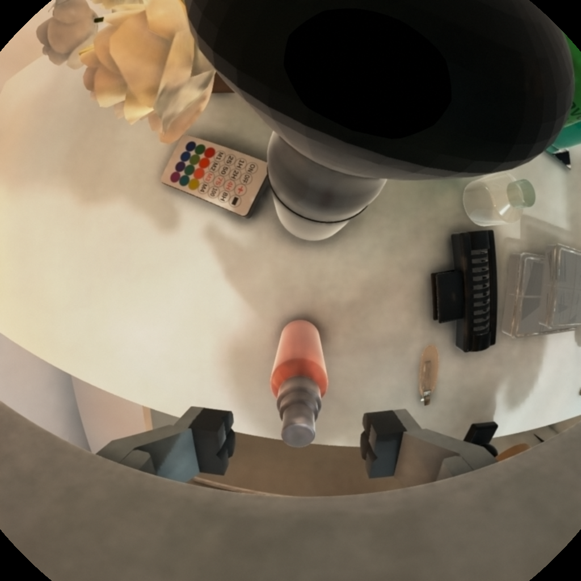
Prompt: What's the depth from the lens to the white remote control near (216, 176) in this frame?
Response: roughly 16.8 cm

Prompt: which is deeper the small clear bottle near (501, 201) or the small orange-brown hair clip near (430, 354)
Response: the small orange-brown hair clip

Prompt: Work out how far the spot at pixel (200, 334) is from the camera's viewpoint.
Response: roughly 20.2 cm

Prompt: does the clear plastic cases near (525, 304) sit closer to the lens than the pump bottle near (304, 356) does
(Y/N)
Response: N

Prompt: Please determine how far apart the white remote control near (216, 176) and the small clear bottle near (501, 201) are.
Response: roughly 20.6 cm

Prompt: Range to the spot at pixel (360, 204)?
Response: roughly 8.7 cm

